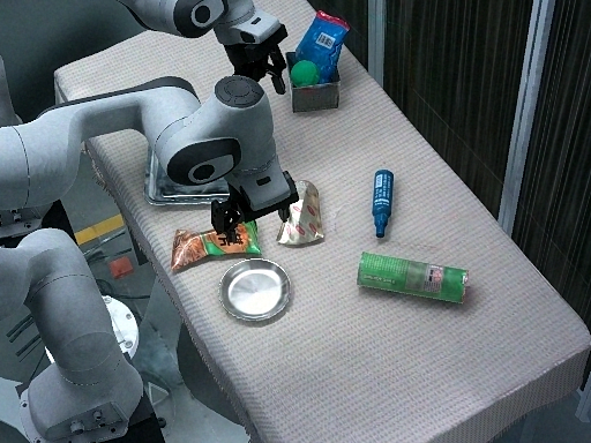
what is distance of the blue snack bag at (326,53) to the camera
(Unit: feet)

approx. 7.6 feet

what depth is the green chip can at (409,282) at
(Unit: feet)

approx. 6.7 feet

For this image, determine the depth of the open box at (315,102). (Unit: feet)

approx. 7.7 feet

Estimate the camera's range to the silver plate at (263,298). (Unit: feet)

approx. 6.9 feet

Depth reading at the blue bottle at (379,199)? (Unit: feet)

approx. 7.1 feet

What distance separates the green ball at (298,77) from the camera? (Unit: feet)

approx. 7.5 feet

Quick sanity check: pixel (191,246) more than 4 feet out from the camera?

yes

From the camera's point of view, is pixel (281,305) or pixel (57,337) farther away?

pixel (281,305)

